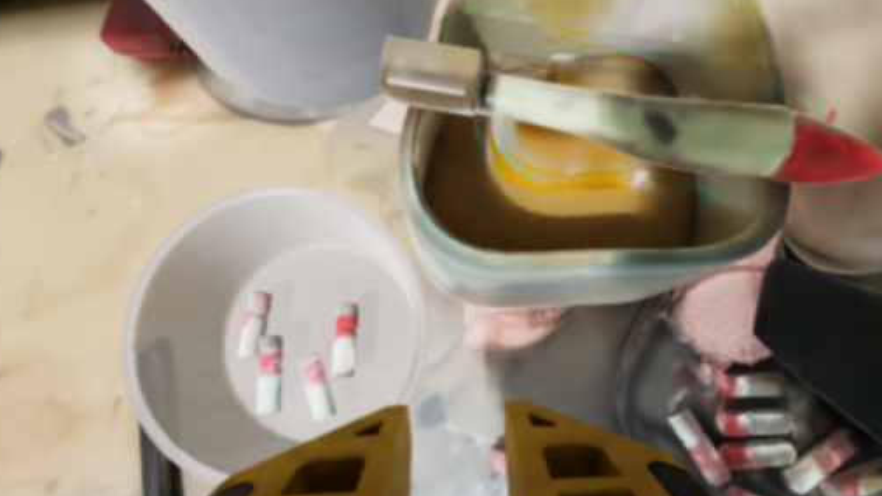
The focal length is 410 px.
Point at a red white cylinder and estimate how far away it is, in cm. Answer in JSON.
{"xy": [823, 453], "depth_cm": 14.0}
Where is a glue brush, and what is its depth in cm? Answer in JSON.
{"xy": [584, 114], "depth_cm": 10.8}
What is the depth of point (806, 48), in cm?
16.0
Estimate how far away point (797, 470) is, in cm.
13.9
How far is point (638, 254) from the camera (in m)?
0.105
